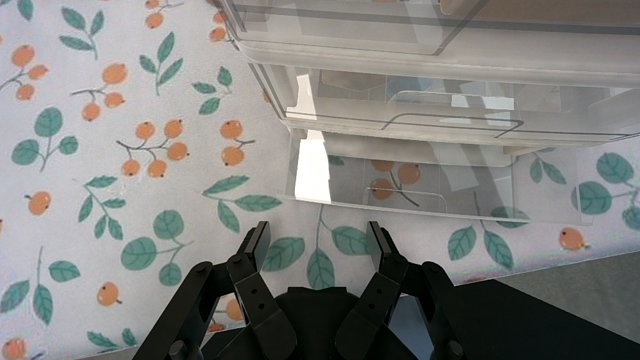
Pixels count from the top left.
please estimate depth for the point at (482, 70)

Approx. 2.5 inches.

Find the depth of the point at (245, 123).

Approx. 8.0 inches.

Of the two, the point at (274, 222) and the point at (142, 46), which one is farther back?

The point at (142, 46).

